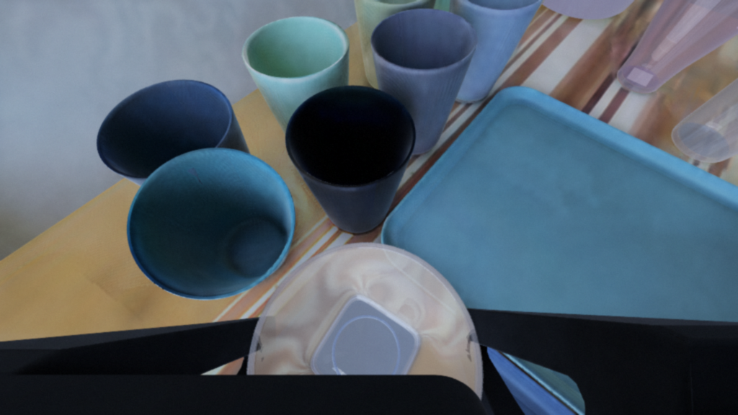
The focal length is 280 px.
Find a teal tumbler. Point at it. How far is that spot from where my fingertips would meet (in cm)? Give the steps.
Where the fingertips would meet: at (365, 329), depth ≈ 10.7 cm
Teal tumbler: at (173, 217), depth ≈ 17.1 cm
Ahead = object depth - fingertip depth = 17.1 - 10.7 = 6.4 cm
Right of the fingertips ≈ -11.8 cm
Down from the fingertips ≈ -4.0 cm
Total distance = √(ahead² + right² + down²) = √(6.4² + (-11.8)² + (-4.0)²) = 14.0 cm
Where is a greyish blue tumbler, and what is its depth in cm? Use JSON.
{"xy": [417, 75], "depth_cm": 19.7}
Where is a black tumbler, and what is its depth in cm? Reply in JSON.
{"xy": [337, 132], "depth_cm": 21.7}
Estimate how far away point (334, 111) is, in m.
0.201
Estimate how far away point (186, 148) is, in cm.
23.1
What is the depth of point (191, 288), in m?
0.145
